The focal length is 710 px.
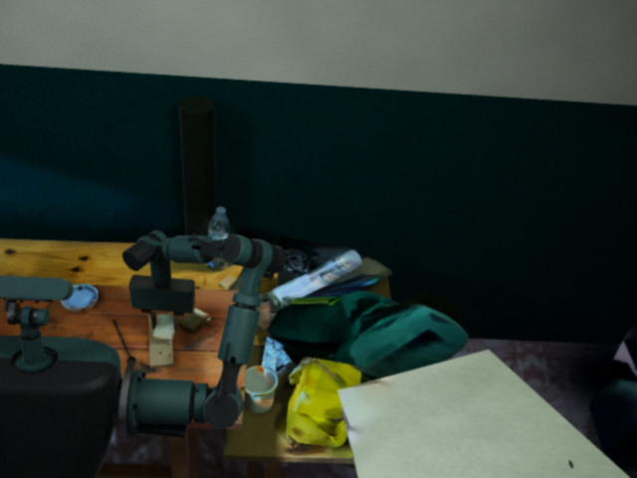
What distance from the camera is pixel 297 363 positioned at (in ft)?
6.191

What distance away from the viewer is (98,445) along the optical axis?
58.30 inches

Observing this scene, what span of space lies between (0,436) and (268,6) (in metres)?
1.513

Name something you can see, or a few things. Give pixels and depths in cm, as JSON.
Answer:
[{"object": "shallow round dish", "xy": [79, 302], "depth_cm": 193.5}, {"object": "plastic cup", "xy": [256, 403], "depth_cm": 184.5}, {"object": "small pale wooden block", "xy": [166, 328], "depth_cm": 181.5}, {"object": "rolled white banner", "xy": [338, 267], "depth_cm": 215.3}]

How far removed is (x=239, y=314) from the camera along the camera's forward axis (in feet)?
4.718

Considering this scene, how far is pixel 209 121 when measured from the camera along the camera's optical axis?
94.58 inches

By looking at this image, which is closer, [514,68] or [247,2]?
[247,2]

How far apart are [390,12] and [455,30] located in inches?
8.99

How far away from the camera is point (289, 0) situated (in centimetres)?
227.8

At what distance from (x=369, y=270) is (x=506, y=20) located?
94.3cm

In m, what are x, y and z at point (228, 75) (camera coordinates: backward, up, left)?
(-2.444, 0.565, 0.311)

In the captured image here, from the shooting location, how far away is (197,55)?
2394 millimetres

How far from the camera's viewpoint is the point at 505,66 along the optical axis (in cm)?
244.1

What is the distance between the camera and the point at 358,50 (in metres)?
2.393

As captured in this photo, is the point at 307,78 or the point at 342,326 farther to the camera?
the point at 307,78

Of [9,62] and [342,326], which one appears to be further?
[9,62]

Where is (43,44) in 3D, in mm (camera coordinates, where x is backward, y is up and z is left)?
(-2359, 648, 916)

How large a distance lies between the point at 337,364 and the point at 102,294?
0.685 meters
